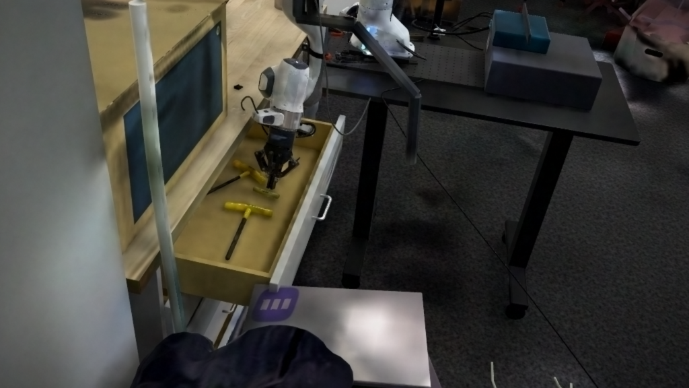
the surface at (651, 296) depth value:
2.57 m
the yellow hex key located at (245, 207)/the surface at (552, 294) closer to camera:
the yellow hex key located at (245, 207)
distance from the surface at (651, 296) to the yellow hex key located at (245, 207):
1.88 m
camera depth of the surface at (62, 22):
0.80 m
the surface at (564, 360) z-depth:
2.24 m
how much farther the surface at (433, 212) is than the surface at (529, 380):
0.72 m
